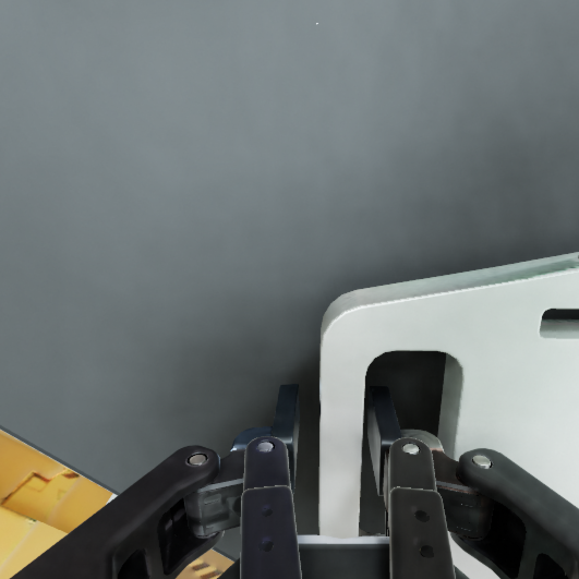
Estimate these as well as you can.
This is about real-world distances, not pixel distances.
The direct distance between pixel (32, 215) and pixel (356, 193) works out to 122 mm.
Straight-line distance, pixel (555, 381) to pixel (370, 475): 97 mm.
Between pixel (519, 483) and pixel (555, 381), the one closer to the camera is pixel (519, 483).
